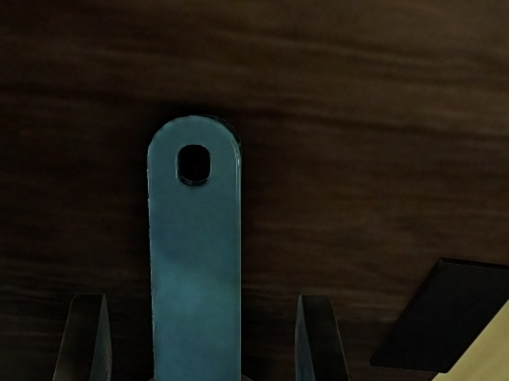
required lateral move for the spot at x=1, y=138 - Left.
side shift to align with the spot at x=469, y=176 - Right by 0.064 m.
